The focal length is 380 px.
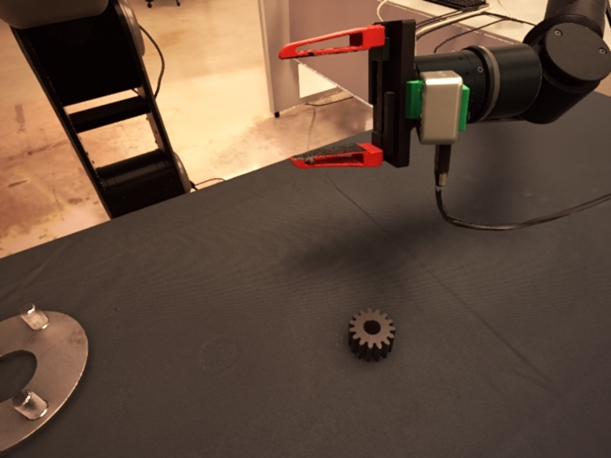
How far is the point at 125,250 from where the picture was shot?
0.464m

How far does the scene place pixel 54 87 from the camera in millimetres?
622

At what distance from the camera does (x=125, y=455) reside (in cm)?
30.0

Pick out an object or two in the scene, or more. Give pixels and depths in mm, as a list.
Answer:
- silver carrier plate [66, 335]: 371 mm
- metal gear [363, 336]: 338 mm

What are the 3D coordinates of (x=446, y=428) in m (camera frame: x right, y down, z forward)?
(0.112, 0.159, 0.304)

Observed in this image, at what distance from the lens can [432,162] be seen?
57.0 centimetres

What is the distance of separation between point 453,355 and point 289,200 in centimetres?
27.7

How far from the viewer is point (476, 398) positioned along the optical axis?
0.320m

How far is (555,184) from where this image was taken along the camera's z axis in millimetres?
521

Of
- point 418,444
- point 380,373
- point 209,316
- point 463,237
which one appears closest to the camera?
point 418,444

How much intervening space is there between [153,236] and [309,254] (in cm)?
19.9

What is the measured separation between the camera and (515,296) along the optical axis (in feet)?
1.288

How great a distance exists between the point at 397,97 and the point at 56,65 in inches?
22.75

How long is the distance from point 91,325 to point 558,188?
0.589 metres

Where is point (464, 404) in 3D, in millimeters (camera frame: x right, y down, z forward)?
(131, 145, 317)

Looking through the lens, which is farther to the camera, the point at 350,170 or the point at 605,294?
the point at 350,170

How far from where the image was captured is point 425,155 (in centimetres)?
58.5

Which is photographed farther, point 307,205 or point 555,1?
point 307,205
